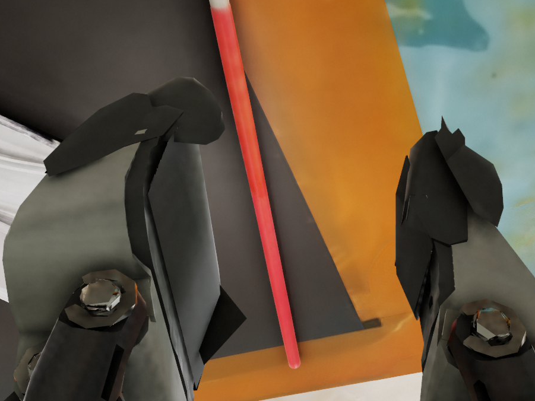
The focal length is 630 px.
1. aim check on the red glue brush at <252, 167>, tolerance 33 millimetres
no
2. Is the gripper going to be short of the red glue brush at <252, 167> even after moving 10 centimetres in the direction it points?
no
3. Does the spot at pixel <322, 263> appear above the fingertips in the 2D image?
no
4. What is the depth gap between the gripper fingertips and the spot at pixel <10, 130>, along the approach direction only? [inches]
about 2.6 inches
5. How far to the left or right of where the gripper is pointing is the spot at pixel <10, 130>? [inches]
left 4.0 inches
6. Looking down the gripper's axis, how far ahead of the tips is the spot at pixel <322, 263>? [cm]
about 7.5 centimetres
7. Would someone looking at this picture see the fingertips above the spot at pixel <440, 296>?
yes
